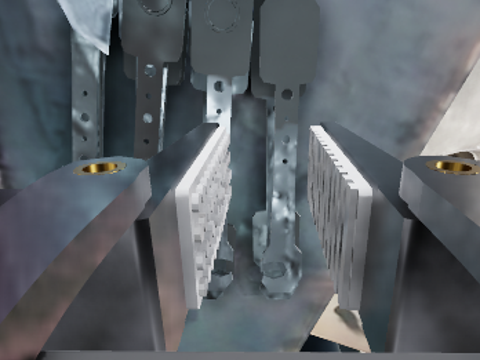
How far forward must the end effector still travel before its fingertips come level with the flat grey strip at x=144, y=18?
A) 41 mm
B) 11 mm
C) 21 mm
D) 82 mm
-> D
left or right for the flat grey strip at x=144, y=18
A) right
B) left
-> B
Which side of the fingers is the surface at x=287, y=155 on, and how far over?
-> Right by 11 mm
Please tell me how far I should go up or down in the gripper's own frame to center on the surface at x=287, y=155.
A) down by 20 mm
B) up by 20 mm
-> A
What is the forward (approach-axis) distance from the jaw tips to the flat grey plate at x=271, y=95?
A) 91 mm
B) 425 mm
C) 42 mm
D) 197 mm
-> A
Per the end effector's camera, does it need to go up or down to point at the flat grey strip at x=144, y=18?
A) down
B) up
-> B
